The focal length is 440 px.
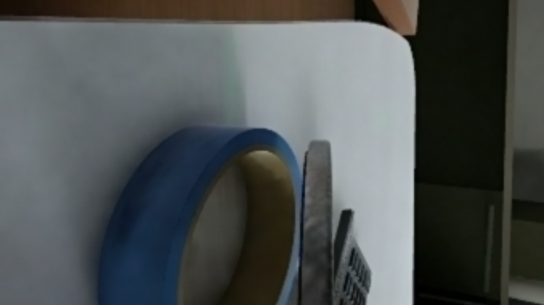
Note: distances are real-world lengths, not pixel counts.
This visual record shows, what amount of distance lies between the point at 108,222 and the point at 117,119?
0.033 metres

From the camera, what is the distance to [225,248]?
0.686 feet

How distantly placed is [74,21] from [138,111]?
0.120 ft

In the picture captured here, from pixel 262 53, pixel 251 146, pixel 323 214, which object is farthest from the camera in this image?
pixel 262 53

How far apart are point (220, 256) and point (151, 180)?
71mm

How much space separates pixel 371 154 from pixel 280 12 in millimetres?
1431

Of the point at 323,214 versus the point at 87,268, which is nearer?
the point at 323,214

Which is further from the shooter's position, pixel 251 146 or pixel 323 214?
pixel 251 146

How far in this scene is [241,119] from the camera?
21.0 cm

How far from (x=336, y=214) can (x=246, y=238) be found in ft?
0.432

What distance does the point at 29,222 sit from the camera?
0.125m

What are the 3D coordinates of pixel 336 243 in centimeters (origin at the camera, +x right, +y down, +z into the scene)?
(4.0, 5.5, 27.7)

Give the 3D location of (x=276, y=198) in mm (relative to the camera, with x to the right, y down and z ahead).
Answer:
(3, 21, 211)

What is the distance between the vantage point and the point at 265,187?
211 mm

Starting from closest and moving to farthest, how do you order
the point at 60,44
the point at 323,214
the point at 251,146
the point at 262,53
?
the point at 323,214 < the point at 60,44 < the point at 251,146 < the point at 262,53

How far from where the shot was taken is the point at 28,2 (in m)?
0.860

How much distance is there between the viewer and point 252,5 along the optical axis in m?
1.543

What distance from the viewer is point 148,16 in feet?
3.696

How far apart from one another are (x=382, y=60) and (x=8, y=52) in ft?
1.181

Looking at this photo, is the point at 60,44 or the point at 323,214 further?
the point at 60,44

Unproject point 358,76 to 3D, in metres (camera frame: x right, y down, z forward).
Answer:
(0.073, -0.064, 0.358)

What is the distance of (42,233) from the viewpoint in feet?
0.423

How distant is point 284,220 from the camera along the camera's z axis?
21.1 centimetres
